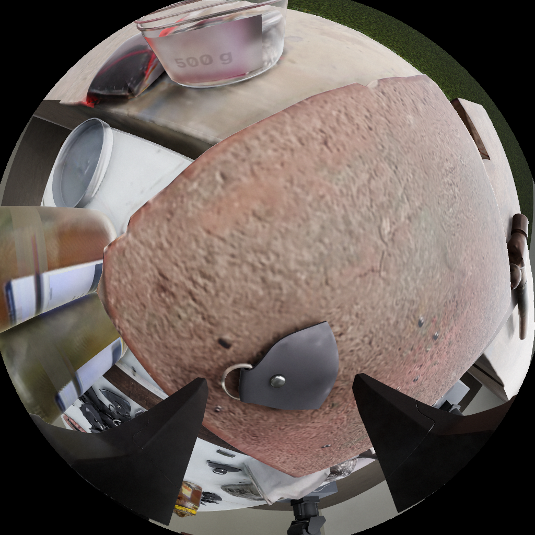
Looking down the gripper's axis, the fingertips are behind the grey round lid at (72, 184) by seven centimetres.
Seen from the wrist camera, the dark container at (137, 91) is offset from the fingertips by thirteen centimetres left.
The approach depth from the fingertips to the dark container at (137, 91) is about five centimetres.
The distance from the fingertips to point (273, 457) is ten centimetres.
